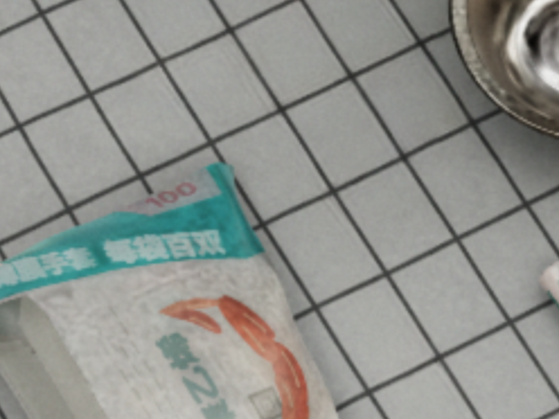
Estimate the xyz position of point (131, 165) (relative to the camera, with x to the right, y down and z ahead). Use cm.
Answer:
(-6.9, -2.0, 196.0)

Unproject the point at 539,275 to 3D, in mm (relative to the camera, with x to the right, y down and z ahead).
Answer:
(121, 31, 1959)

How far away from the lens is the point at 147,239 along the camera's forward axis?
1.905m

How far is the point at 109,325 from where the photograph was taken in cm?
187.2

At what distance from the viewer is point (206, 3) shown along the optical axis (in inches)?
78.85

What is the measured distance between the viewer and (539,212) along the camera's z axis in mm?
1973

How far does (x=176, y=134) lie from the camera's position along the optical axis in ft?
6.463

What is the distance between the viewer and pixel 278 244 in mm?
1951

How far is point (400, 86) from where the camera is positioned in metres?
1.993

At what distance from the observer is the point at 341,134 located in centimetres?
198.0

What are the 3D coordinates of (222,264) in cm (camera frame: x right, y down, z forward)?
(-2.6, 2.5, 190.8)

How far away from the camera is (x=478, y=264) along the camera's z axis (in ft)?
6.425
